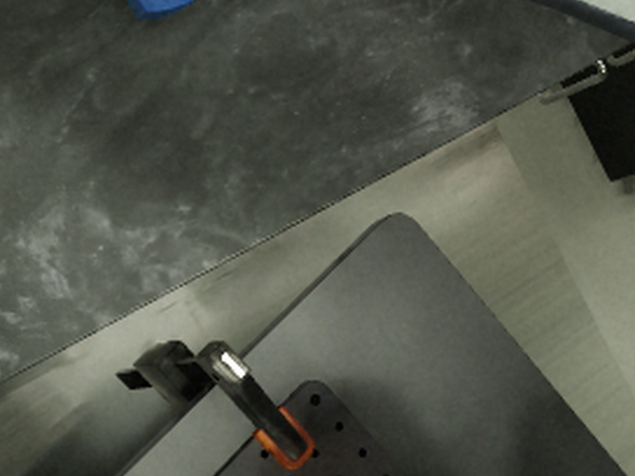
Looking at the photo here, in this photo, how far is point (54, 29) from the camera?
28.93 inches

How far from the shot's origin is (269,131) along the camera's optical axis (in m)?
0.782

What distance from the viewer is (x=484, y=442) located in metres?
0.847

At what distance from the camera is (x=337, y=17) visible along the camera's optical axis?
81.4cm

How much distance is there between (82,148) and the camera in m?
0.731

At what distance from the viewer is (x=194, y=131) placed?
2.497 feet

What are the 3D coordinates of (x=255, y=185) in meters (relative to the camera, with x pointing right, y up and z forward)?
(-0.041, 0.036, 0.772)

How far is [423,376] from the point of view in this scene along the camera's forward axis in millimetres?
836

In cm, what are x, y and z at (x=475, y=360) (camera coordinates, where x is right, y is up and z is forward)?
(11.9, -9.2, 85.4)

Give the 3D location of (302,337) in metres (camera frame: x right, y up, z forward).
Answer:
(-0.010, -0.069, 0.804)

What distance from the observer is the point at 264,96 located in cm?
78.4

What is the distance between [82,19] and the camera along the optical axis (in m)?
0.743
